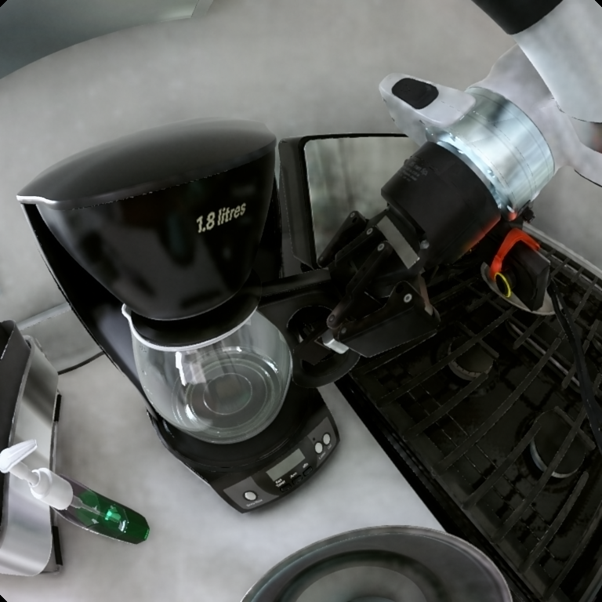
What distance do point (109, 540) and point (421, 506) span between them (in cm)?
34.4

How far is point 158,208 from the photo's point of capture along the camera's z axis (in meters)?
0.11

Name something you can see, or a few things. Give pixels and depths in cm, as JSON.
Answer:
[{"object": "soap bottle", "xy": [111, 513], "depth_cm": 16.3}, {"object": "stove grate", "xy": [386, 406], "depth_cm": 30.4}]

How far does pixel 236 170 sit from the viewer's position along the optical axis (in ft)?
0.40

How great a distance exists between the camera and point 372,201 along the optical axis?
367 mm

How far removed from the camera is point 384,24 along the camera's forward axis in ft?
1.08

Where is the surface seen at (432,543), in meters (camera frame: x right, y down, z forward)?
(0.102, 0.188, 0.153)

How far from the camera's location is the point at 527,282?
6.46 inches

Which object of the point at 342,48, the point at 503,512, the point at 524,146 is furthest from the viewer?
the point at 342,48

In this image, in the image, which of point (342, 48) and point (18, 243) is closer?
point (18, 243)

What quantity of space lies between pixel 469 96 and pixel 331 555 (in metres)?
0.37

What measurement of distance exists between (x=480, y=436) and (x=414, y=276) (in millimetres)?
231

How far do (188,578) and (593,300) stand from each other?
0.96 metres

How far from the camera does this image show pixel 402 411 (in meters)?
0.30

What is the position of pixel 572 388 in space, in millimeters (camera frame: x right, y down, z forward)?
(471, 151, 329)

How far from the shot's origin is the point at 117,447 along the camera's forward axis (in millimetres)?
288

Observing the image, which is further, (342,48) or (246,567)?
(342,48)

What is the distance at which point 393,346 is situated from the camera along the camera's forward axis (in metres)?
0.17
